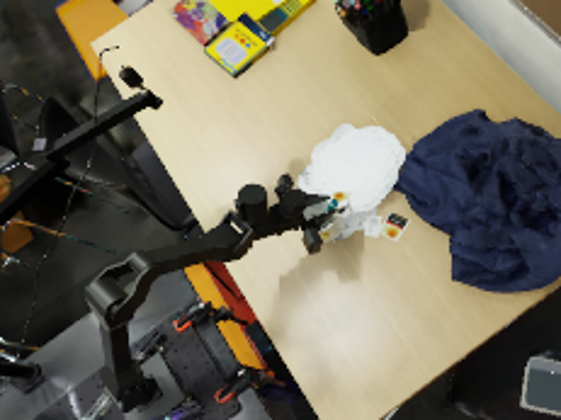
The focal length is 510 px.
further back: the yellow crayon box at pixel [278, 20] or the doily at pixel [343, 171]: The yellow crayon box.
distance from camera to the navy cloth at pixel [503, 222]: 108 centimeters.
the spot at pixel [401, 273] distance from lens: 117 centimeters.
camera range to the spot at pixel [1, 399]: 143 centimeters.
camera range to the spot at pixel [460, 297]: 109 centimeters.
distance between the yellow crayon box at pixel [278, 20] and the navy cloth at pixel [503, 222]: 93 centimeters.
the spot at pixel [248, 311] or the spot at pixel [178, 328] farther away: The spot at pixel [248, 311].
